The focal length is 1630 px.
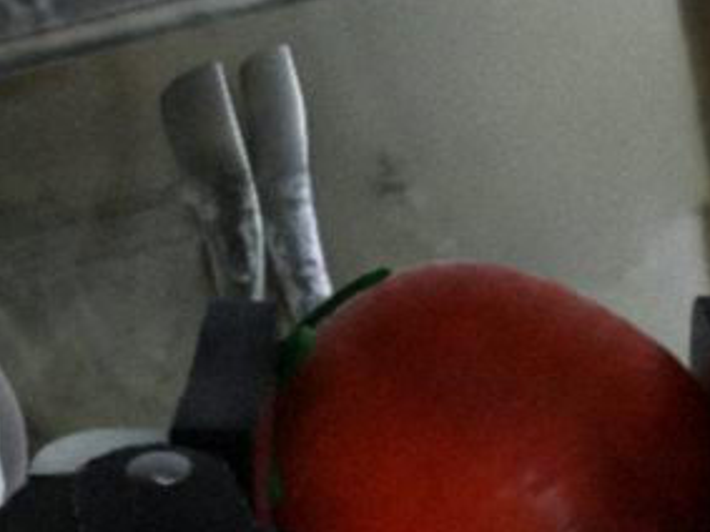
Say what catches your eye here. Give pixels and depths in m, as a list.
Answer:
- fork [279, 99]: 0.372 m

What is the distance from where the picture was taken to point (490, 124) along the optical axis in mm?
380

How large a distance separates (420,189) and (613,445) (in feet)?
0.803

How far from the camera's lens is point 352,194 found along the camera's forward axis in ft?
1.267

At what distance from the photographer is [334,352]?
0.153 metres

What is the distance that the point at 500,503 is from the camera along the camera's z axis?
0.142 meters

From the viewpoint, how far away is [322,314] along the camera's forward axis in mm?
164

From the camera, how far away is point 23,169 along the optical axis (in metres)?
0.380

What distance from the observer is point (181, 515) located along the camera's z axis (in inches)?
4.68

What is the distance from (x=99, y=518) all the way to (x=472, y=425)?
0.038m

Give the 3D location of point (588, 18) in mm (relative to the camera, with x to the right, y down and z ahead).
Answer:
(54, -57, 370)

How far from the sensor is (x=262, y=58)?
370mm

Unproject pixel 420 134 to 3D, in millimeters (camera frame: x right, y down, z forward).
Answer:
(15, -31, 380)
